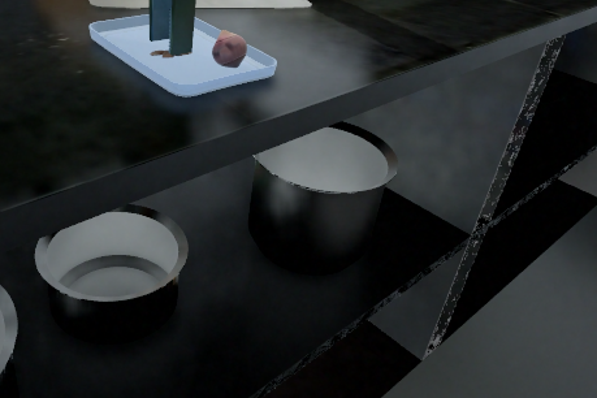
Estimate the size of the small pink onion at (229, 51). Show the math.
Real size ~ 3.4 cm
Edge pixels: (222, 66), (237, 35)
Size in pixels = sqrt((237 - 222)**2 + (66 - 35)**2) = 34 px
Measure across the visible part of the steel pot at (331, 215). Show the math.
Real size ~ 21.3 cm
Edge pixels: (253, 172), (375, 218)
Size in pixels = sqrt((375 - 253)**2 + (218 - 172)**2) = 130 px
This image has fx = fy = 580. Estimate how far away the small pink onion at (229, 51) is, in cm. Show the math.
Depth = focal length * real size / size in pixels = 580 * 3.4 / 34 = 58.0 cm
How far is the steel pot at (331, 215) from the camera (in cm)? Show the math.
Depth = focal length * real size / size in pixels = 580 * 21.3 / 130 = 95.0 cm
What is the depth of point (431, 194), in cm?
115.9
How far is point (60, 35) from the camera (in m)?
0.649
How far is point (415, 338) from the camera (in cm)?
130.9
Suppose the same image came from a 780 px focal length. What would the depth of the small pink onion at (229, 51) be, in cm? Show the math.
Depth = focal length * real size / size in pixels = 780 * 3.4 / 34 = 78.0 cm
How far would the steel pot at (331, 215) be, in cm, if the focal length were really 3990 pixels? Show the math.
Depth = focal length * real size / size in pixels = 3990 * 21.3 / 130 = 653.7 cm
